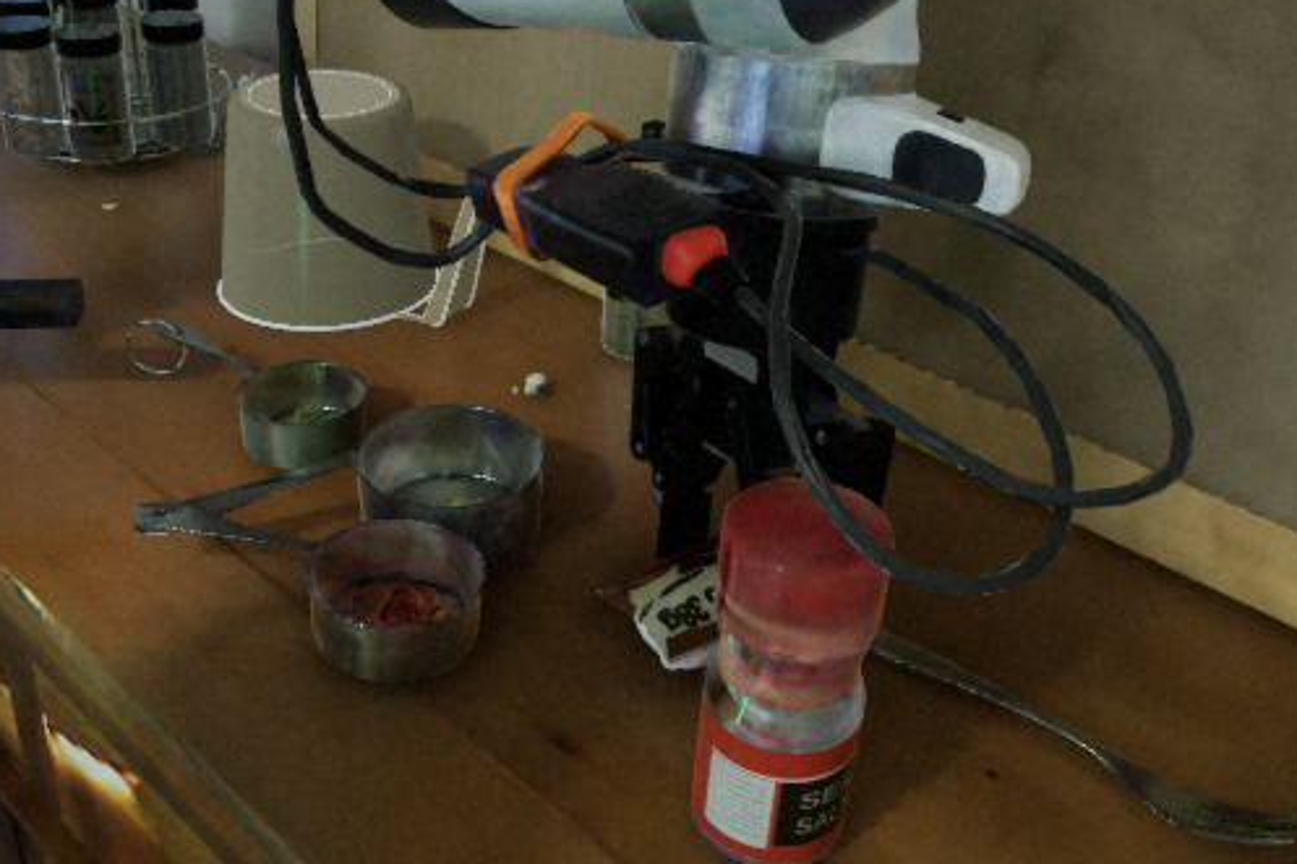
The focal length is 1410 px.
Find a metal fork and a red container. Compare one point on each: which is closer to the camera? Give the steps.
Metal fork: at (1186, 818), depth ~ 50.5 cm
Red container: at (776, 742), depth ~ 45.0 cm
Comparison: 45.0 < 50.5
Closer: red container
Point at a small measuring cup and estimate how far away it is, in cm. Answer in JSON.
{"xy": [301, 387], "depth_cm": 72.8}
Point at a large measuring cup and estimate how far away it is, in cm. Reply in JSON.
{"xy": [510, 458], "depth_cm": 66.7}
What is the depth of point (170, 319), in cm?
82.0
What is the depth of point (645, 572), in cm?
59.4
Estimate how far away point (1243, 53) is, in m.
0.56
